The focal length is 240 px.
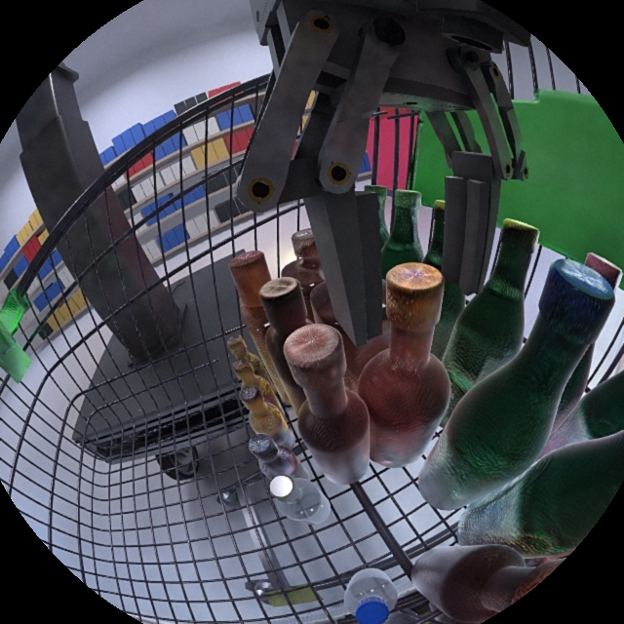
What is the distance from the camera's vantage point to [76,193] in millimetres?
264

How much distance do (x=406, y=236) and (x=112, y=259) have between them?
0.506m

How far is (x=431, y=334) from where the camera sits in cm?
12.1

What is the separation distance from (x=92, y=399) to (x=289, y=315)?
2.130 feet

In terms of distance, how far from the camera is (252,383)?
0.706 ft

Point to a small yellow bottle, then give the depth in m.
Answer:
(257, 408), 0.180 m

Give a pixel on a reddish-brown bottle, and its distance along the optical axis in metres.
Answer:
[398, 434], 0.142 metres

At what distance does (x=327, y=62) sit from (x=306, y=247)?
0.199 metres

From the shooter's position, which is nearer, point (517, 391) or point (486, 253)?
point (517, 391)

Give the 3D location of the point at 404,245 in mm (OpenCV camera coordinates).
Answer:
(97, -70, 239)

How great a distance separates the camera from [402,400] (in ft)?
0.447

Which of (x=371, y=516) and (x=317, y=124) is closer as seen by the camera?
(x=317, y=124)

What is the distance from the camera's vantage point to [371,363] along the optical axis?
0.552ft

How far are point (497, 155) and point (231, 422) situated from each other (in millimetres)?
510

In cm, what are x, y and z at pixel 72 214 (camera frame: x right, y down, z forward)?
(-25.9, -10.5, 15.8)

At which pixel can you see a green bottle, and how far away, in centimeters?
(460, 469), 9.6 centimeters

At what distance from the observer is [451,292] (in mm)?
185

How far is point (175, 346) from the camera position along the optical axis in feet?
1.594

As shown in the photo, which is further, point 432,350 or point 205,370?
point 205,370

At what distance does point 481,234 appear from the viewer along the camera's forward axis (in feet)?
0.284

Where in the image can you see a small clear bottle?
(292, 504)

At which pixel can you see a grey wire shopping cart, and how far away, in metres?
(235, 497), 0.450 metres
